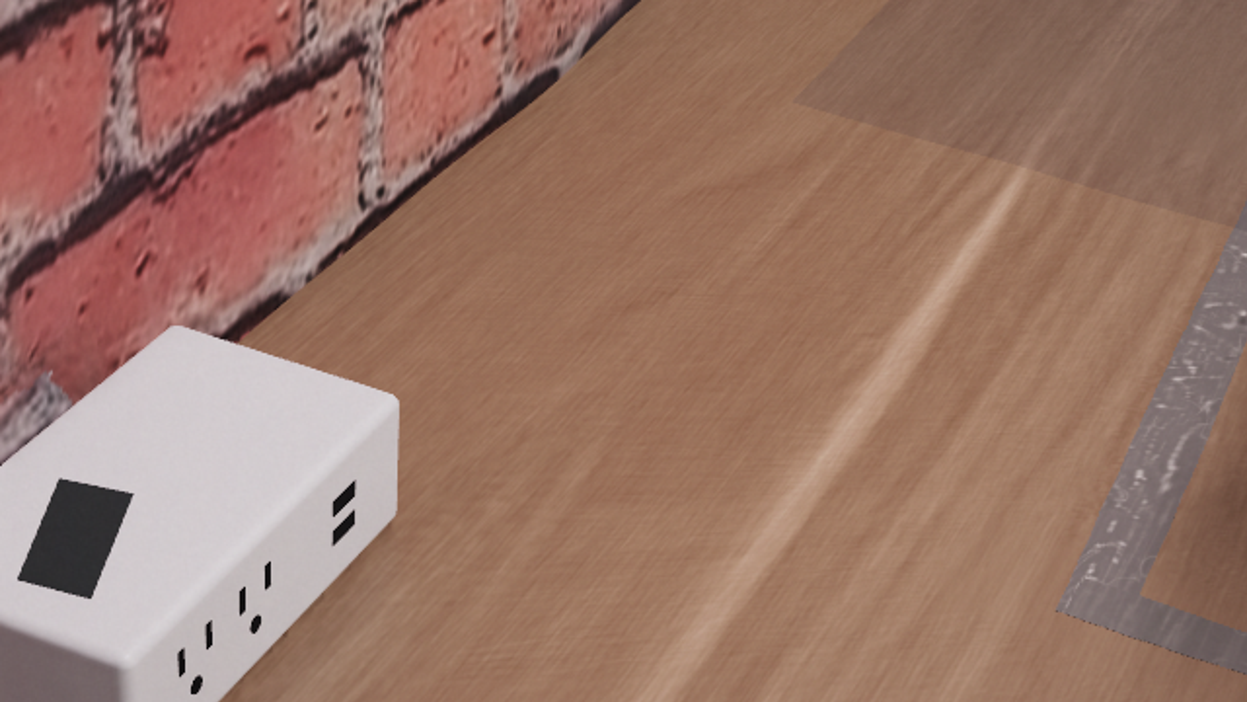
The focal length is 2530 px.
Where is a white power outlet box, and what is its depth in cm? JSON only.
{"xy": [160, 474], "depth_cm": 67.4}
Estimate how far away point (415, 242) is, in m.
0.88
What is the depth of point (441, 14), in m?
0.88
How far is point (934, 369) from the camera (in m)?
0.84
